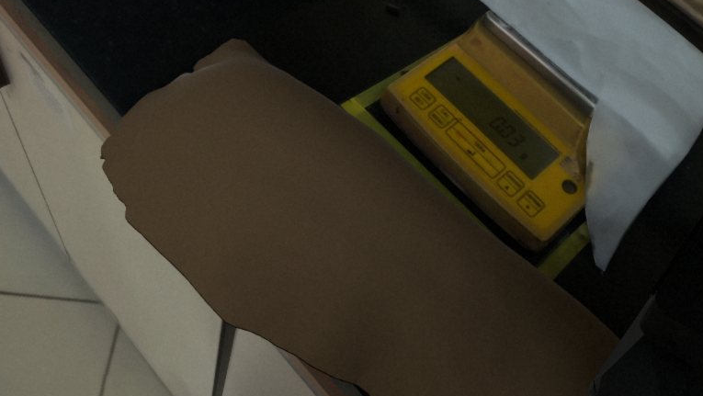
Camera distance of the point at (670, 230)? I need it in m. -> 0.468
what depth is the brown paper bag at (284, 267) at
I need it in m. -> 0.332
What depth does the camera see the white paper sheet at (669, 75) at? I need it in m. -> 0.441
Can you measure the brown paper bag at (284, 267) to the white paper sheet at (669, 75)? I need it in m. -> 0.333
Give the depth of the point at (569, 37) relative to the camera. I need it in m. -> 0.443
